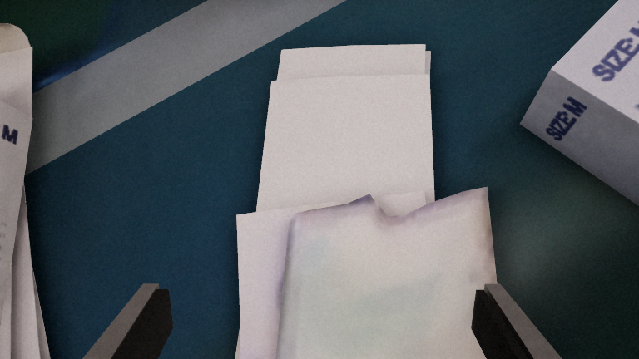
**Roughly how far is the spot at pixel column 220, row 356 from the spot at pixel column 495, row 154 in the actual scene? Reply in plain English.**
Looks like 157 mm.

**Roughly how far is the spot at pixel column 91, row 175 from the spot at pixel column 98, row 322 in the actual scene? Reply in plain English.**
Looks like 78 mm.

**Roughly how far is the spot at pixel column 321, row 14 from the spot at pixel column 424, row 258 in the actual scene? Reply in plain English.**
Looks like 158 mm.

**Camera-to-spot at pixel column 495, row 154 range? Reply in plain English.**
It's 209 mm away.

